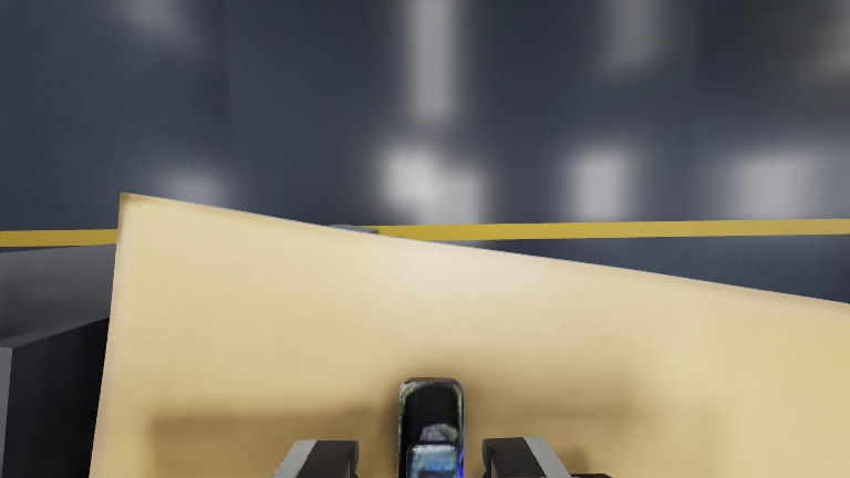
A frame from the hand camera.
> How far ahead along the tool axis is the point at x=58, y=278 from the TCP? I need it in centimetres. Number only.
10.6
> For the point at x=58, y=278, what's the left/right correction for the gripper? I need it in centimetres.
21.1 left
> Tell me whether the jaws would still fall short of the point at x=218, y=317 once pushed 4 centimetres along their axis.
nope
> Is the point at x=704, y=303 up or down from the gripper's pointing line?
up
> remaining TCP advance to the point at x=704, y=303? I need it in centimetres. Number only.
3.3
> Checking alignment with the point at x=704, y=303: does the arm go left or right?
right
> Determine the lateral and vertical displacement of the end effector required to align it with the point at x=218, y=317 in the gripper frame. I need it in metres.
0.070 left; 0.032 up
